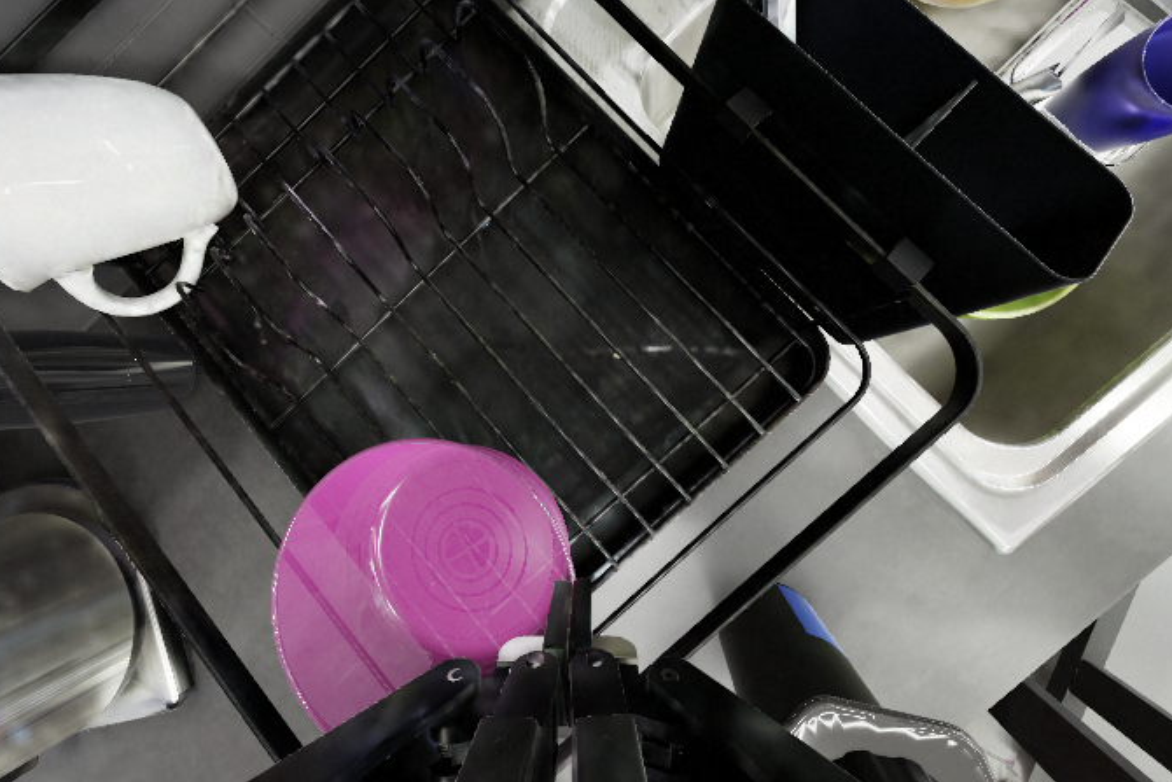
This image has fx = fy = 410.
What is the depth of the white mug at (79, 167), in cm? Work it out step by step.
Physical size: about 10.8 cm
Opposite edges: (79, 75), (79, 300)
Size in pixels = 300 - 75 = 225 px
Depth = focal length * physical size / size in pixels = 410 * 10.8 / 225 = 19.7 cm
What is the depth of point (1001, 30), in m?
0.396
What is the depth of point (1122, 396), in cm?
25.3
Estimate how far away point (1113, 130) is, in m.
0.314
